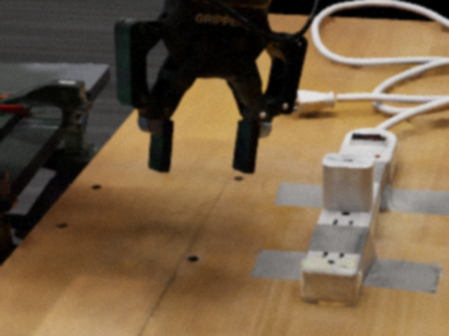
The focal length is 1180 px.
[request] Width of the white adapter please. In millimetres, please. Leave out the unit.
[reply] 42
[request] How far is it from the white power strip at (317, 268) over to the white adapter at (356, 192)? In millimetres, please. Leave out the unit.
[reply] 99
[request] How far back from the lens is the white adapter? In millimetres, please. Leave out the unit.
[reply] 972
